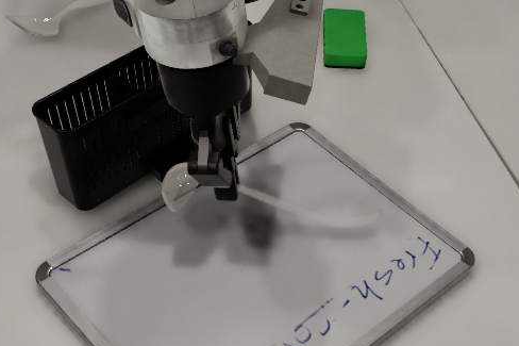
(1) Find the distance between the green eraser at <344, 25> and the clear spoon at <45, 29>.
A) 39.1 centimetres
B) 19.3 centimetres
C) 9.5 centimetres
Solution: A
(2) Hey, how wide's the green eraser at <344, 25>?
A) 5.5 centimetres
B) 3.7 centimetres
C) 12.6 centimetres
D) 8.3 centimetres
Solution: A
(3) I want to know how far the green eraser at <344, 25> is from the camera.
A) 52.0 centimetres
B) 108.7 centimetres
Solution: B
(4) How far away does the clear spoon at <45, 29> sit from the point where this was shot?
A) 75.2 centimetres
B) 52.8 centimetres
C) 152.6 centimetres
D) 107.1 centimetres
Solution: D
